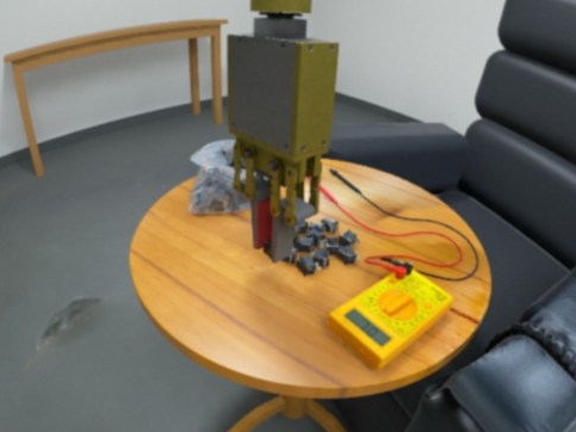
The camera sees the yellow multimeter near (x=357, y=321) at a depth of 13.0 inches.
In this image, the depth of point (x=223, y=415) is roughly 31.6 inches.
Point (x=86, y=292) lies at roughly 44.4 inches from the camera.
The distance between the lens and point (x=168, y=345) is 38.4 inches.
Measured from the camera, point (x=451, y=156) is 33.1 inches away.
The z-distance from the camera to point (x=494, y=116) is 34.7 inches.
